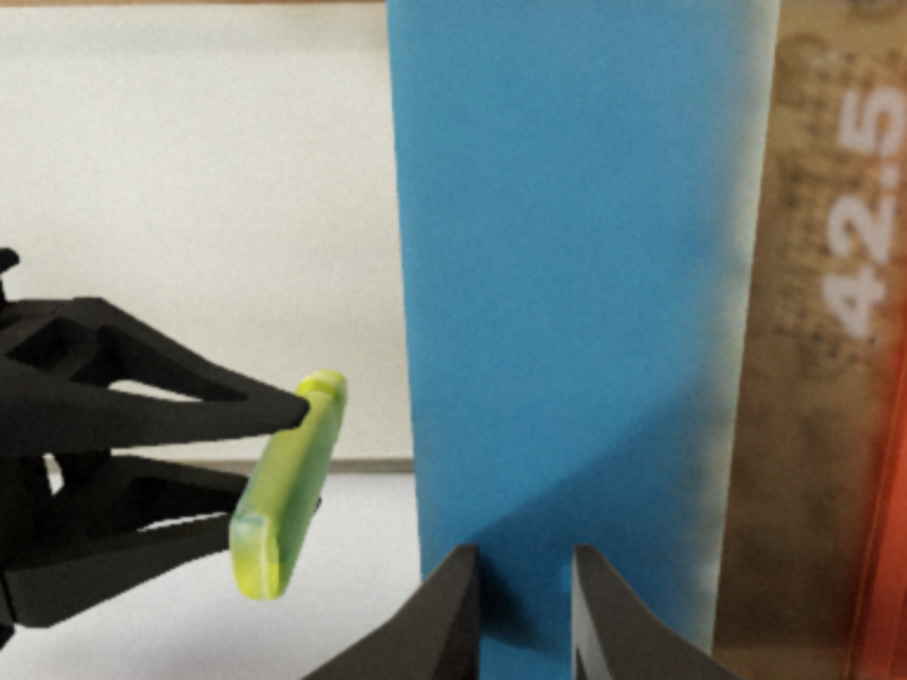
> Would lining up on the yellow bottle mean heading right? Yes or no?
no
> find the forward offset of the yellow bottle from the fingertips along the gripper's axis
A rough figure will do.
11 centimetres
